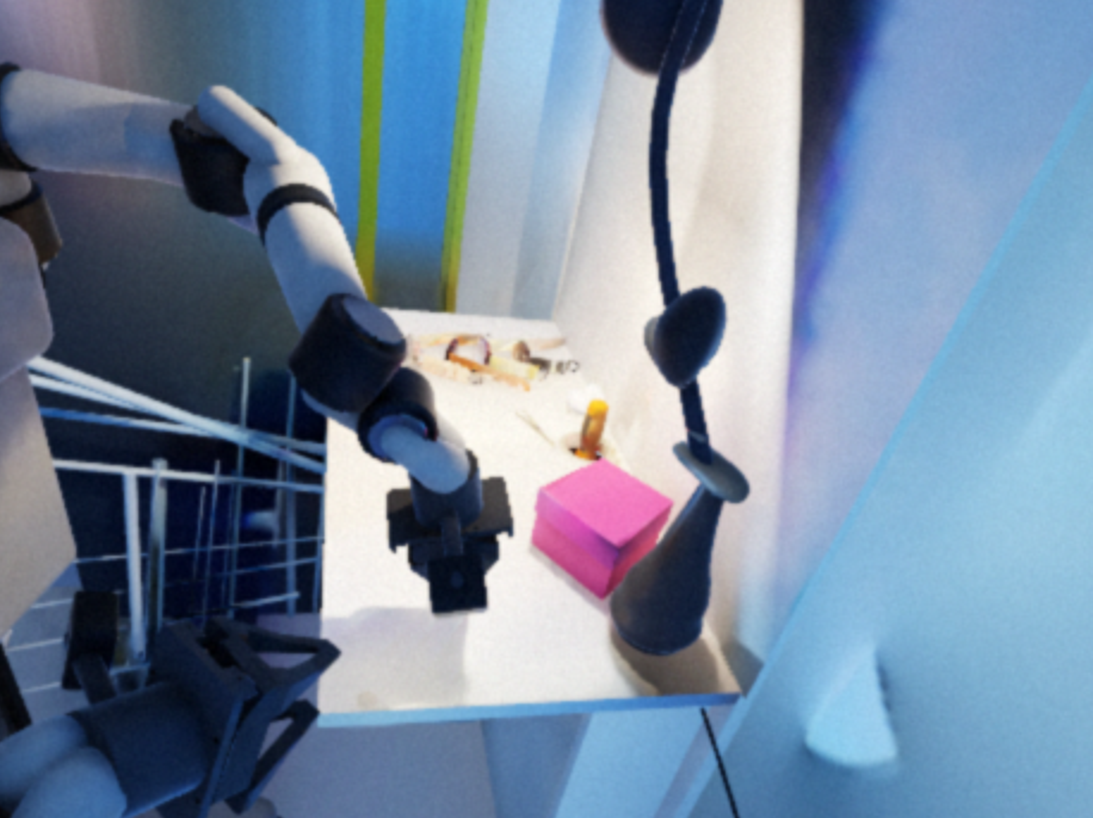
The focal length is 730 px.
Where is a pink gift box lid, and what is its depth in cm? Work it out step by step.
Location: (626, 518)
Opposite edges: (563, 474), (646, 539)
Size in pixels = √((646 − 563)² + (539 − 474)²) = 105 px
True size ≈ 10.8 cm
Distance = focal length × true size / size in pixels = 730 × 10.8 / 105 = 75.1 cm
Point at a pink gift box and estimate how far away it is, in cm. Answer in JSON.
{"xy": [559, 547], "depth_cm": 74.6}
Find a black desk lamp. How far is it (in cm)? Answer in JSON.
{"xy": [669, 583], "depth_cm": 62.2}
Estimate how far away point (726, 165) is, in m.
0.701
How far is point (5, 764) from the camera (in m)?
0.320
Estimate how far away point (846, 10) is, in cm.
53.7
